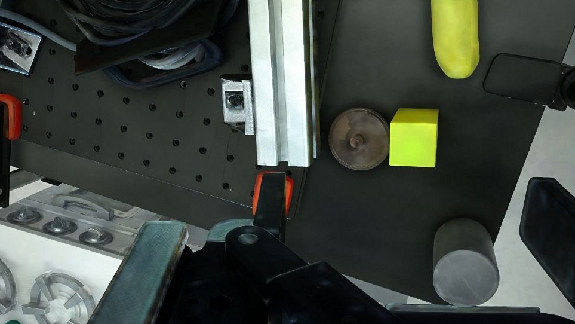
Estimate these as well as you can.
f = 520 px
### what depth is the grey cylinder near (x=463, y=283) at
Measure in cm. Digits only.
35.8

### Of the two, the brown round lid near (x=368, y=131) and the yellow block near (x=420, y=129), which one is farther back?
brown round lid

### Which is the more faraway one, the yellow toy banana near (x=460, y=31) or the spot at (x=380, y=223)?
spot at (x=380, y=223)

### Tell me how far into the scene the coiled black cable near (x=107, y=8) sits, measured from the camera. Measure in cm. Digits only.
39.1

### Please report the distance between the lens and the spot at (x=463, y=284). Measure in cm. Digits only.
35.8

### Which is at a greater distance from the camera, the spot at (x=37, y=24) or the spot at (x=112, y=303)?
spot at (x=37, y=24)

